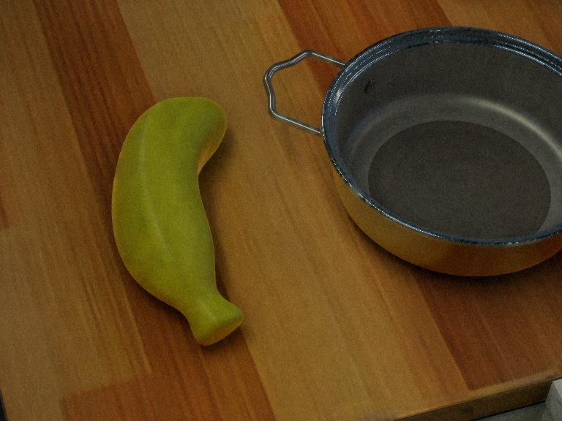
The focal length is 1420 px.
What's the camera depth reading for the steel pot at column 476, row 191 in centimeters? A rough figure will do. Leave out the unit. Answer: 48
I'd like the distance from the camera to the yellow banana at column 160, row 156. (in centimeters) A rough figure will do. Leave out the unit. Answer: 44
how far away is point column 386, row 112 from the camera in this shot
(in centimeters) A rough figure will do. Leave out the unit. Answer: 50
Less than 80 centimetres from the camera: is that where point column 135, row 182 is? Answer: Yes
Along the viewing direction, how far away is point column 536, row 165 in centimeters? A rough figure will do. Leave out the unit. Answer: 49
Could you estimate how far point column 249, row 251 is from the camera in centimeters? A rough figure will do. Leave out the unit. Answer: 46
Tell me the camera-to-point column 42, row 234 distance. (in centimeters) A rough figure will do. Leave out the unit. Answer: 46
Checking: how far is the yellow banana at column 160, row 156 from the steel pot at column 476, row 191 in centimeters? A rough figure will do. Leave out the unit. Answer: 11
